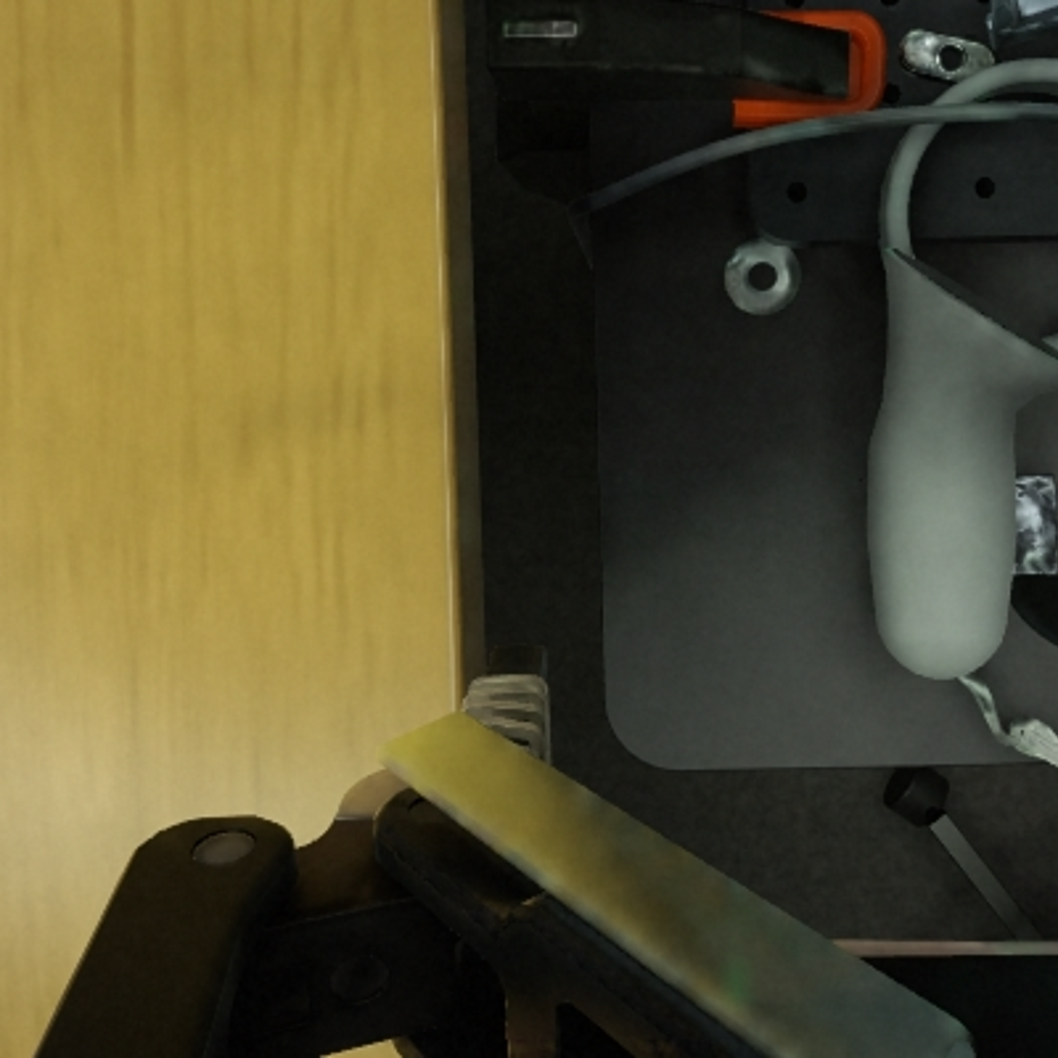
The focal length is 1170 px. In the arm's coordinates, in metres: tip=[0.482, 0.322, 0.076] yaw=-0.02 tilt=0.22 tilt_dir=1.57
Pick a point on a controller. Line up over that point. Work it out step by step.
Controller: at (937, 556)
Where the gripper would land: (741, 547)
Gap right in the image ≈ 0.046 m
Gap up in the image ≈ 0.002 m
Image right, in the arm's axes = (cos(yaw), sin(yaw)) = (cos(-0.02), sin(-0.02)) = (1.000, -0.020)
Image up, in the arm's axes = (-sin(yaw), cos(yaw)) = (0.020, 1.000)
Move = gap right · image right + gap up · image up = 0.046 · (1.000, -0.020) + 0.002 · (0.020, 1.000) = (0.046, 0.001) m
New position = tip + move = (0.482, 0.322) + (0.046, 0.001) = (0.528, 0.323) m
Length of the move = √(0.046² + 0.001²) = 0.046 m
Lined up already (within 0.02 m)? 0.046 ≥ 0.02, so no
